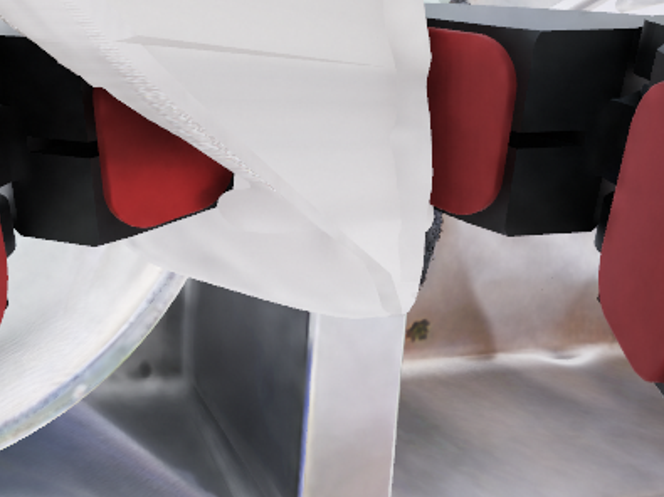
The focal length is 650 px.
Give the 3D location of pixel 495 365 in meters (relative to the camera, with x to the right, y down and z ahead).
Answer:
(0.160, 0.115, 0.674)

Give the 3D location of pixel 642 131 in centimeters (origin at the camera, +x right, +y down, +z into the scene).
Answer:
(4.0, -1.5, 8.8)

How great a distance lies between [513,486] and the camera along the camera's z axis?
17.85 inches

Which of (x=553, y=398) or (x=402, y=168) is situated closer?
(x=402, y=168)

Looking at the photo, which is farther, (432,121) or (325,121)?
(432,121)

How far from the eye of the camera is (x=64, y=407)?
14.55 inches

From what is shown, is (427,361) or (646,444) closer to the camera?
(646,444)

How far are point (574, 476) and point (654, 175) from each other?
0.443 m

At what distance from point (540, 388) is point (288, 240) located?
546mm

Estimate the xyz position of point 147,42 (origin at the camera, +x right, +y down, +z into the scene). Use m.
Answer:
(-0.025, -0.028, 0.083)

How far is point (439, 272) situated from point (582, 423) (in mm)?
178

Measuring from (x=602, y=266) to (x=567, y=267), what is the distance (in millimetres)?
651

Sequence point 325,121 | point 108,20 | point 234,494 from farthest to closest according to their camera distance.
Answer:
point 234,494, point 325,121, point 108,20

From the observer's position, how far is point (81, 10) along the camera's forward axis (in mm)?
78

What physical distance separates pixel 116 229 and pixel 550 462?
0.449 metres

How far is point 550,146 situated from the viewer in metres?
0.121

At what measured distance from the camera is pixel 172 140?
11.7 cm

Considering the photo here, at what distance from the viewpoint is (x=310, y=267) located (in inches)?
5.21

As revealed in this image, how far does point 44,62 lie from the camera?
0.332ft

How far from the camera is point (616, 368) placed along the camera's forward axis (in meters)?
0.698

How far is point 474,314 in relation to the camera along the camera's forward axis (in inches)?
26.55

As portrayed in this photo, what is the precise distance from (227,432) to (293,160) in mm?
378

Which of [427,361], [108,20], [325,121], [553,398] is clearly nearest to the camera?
[108,20]
